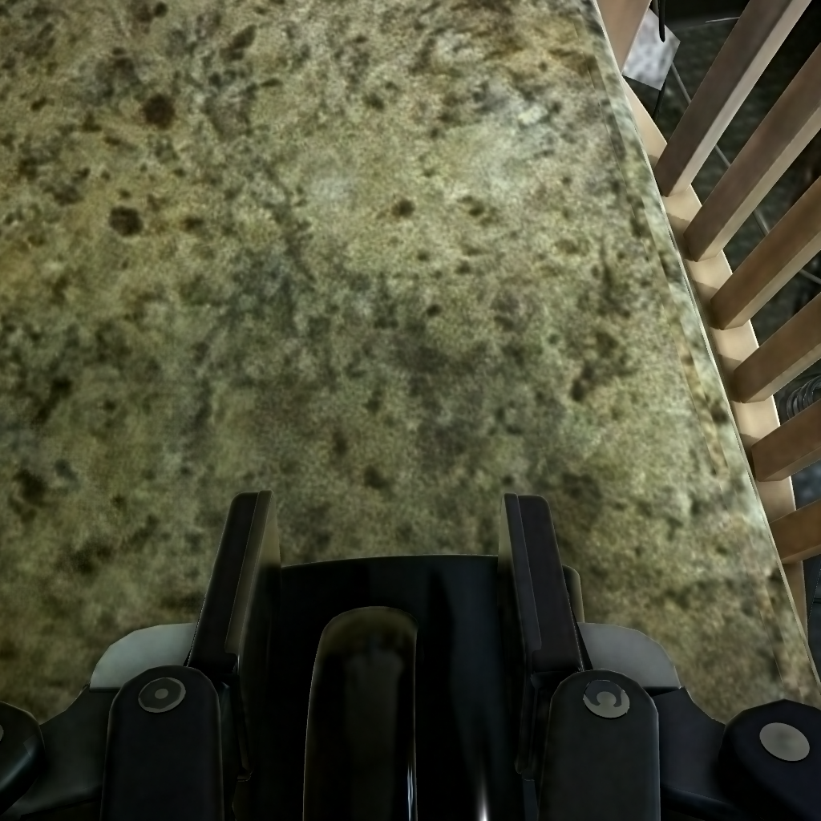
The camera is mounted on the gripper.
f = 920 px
Relative to the hand, does the spot at pixel (309,590) fall on the left or right? Answer in a sentence.
In this image, the spot at pixel (309,590) sits on the gripper's left.
lateral offset of the spot at pixel (325,522) from the gripper fingers? Answer in a sentence.
The left/right displacement of the spot at pixel (325,522) relative to the tool tip is 2.2 cm left.
How far are the pincers' tips from the spot at pixel (797,632)? Answer in a sentence.
The Euclidean distance from the gripper fingertips to the spot at pixel (797,632) is 15.7 cm.
how far is the spot at pixel (309,590) in front of gripper along the direction its pointing
Answer in a sentence.
The forward offset of the spot at pixel (309,590) from the gripper's fingertips along the gripper's pointing direction is 1.6 cm.
